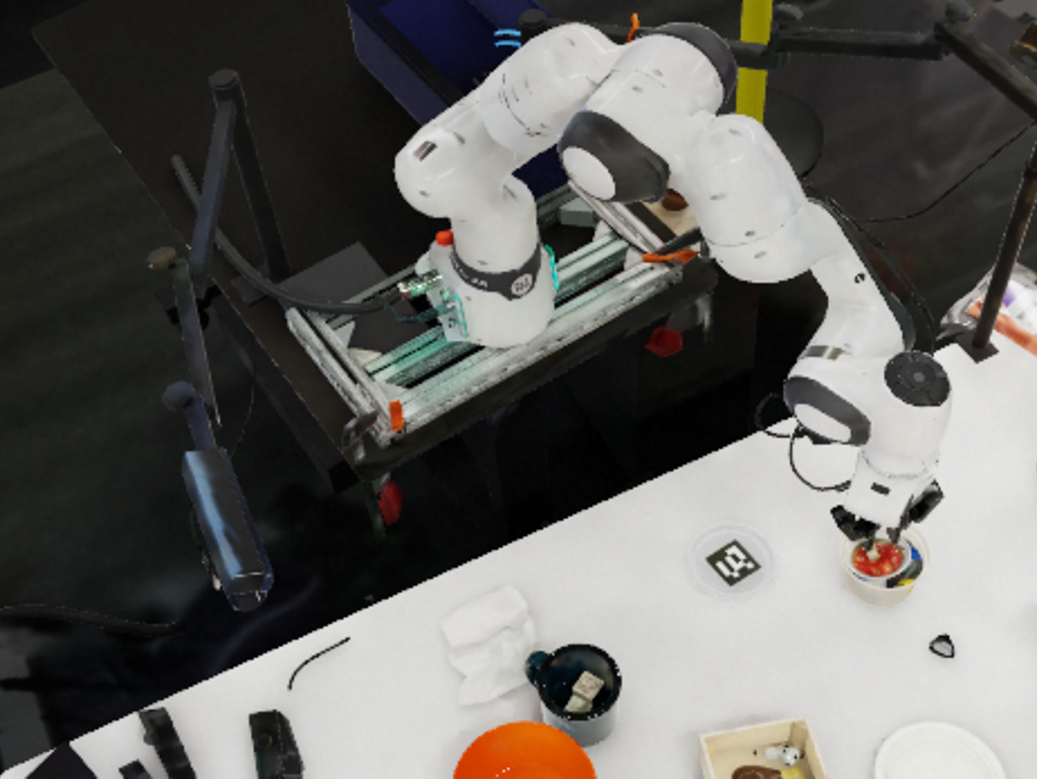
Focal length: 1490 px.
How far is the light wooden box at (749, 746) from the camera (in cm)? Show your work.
True size: about 14.3 cm
Edge pixels: (698, 746), (817, 746)
Apparent size = 817 - 698 = 119 px
Distance = focal length * true size / apparent size = 1490 * 14.3 / 119 = 179.1 cm
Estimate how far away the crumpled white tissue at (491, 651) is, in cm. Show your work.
True size: about 13.0 cm
Edge pixels: (467, 603), (510, 688)
Apparent size = sqrt((510 - 467)^2 + (688 - 603)^2) = 95 px
Distance = focal length * true size / apparent size = 1490 * 13.0 / 95 = 203.9 cm
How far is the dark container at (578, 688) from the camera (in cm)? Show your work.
True size: about 12.9 cm
Edge pixels: (562, 646), (600, 742)
Apparent size = sqrt((600 - 562)^2 + (742 - 646)^2) = 103 px
Distance = focal length * true size / apparent size = 1490 * 12.9 / 103 = 186.6 cm
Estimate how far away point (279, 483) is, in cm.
313.6
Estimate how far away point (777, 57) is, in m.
2.013
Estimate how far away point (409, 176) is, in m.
1.786
